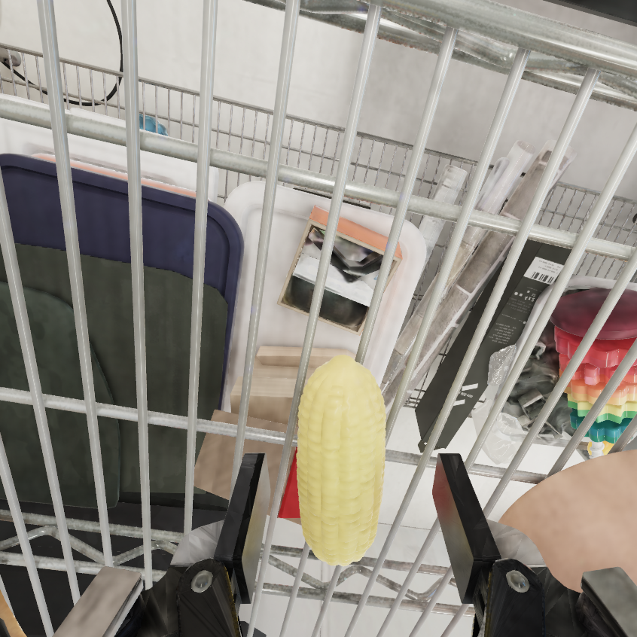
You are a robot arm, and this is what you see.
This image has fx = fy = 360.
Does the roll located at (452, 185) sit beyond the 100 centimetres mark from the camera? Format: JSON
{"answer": false}
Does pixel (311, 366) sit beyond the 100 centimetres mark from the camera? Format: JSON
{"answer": false}
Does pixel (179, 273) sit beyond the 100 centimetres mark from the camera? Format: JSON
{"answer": false}
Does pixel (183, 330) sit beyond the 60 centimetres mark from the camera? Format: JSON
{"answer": false}
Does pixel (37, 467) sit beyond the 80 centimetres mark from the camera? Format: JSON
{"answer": false}
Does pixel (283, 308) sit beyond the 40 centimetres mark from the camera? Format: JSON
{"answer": true}
